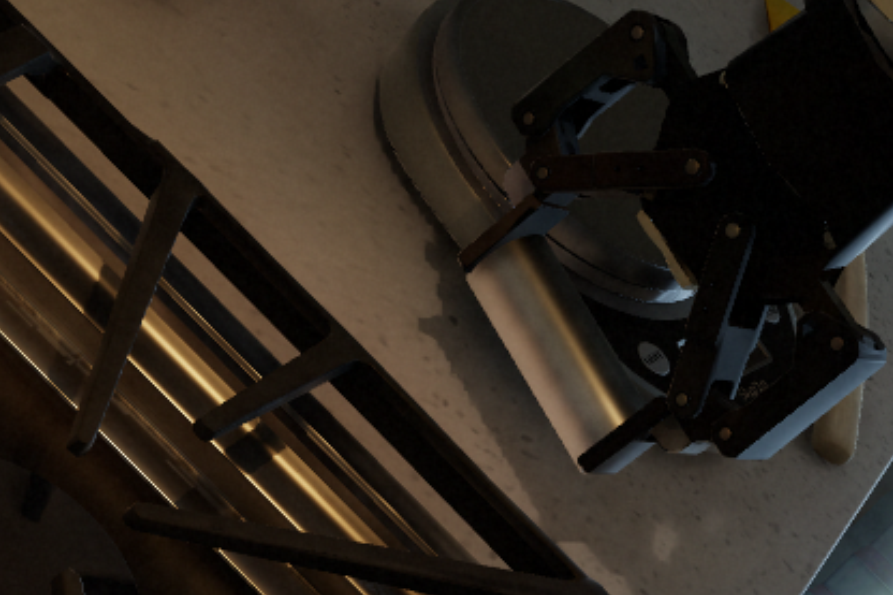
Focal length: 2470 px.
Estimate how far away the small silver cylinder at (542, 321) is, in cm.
87.3
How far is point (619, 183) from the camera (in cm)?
80.8
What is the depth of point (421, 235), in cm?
91.0
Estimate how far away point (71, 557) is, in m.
0.69
